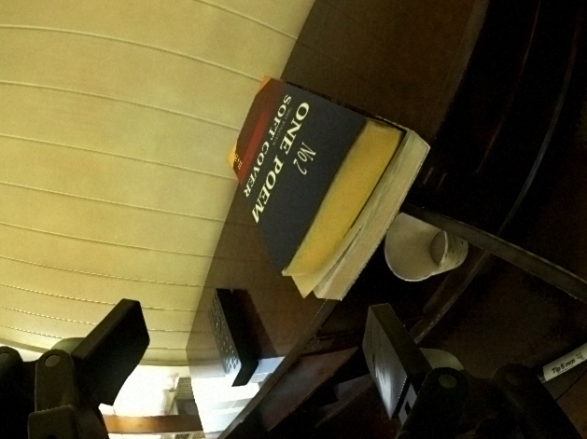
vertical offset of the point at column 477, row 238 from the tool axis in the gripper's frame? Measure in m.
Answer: Up by 0.017 meters
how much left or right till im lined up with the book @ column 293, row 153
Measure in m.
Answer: Right by 0.020 meters
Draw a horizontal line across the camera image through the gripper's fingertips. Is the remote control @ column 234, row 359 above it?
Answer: No
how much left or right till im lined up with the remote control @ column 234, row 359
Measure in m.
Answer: Left by 0.042 meters
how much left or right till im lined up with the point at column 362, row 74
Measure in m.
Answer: Right by 0.083 meters
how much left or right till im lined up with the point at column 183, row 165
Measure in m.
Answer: Left by 0.140 meters
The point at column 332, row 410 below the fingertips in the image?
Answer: Yes
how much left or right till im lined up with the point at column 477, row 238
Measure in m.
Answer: Right by 0.131 meters
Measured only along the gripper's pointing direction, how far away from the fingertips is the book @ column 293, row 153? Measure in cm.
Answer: 9.1 centimeters
